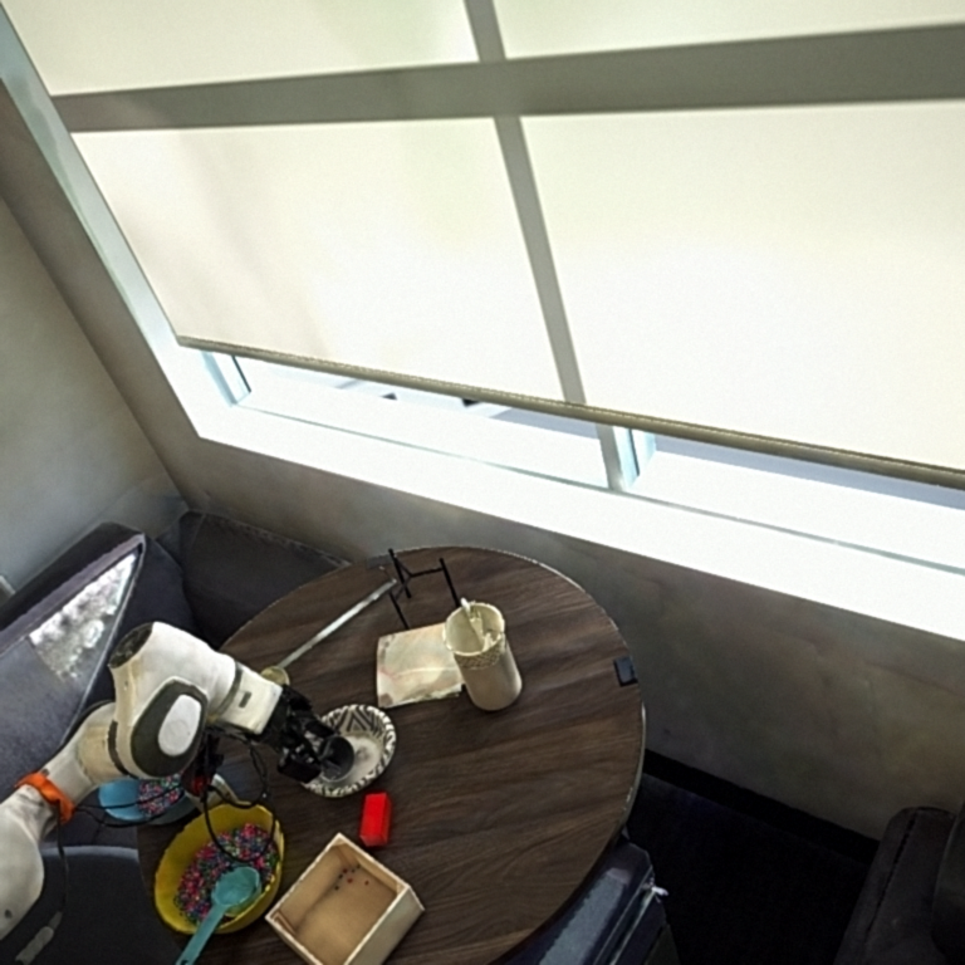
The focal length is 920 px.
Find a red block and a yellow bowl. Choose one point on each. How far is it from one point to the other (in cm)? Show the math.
Red block: pixel (373, 812), depth ≈ 123.6 cm
Yellow bowl: pixel (180, 851), depth ≈ 123.7 cm
Offset in the image plane ≈ 26.6 cm
Depth offset = 123.7 - 123.6 = 0.1 cm
Straight-line distance = sqrt(offset in the image plane^2 + depth offset^2) = sqrt(26.6^2 + 0.1^2) = 26.6 cm
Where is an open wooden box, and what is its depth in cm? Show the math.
Pixel: (331, 916)
Edge pixels: (301, 874), (390, 952)
Span in the image = sqrt((390 - 301)^2 + (952 - 874)^2) = 118 px
True span ≈ 14.5 cm
Depth = focal length * true span / span in the image = 920 * 14.5 / 118 = 113.1 cm
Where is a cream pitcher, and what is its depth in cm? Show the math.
Pixel: (503, 672)
Edge pixels: (466, 686), (516, 666)
Span in the image = sqrt((516 - 466)^2 + (686 - 666)^2) = 54 px
True span ≈ 7.8 cm
Depth = focal length * true span / span in the image = 920 * 7.8 / 54 = 132.9 cm
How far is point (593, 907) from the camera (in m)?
1.522
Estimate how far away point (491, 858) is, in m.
1.176
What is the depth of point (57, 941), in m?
1.681
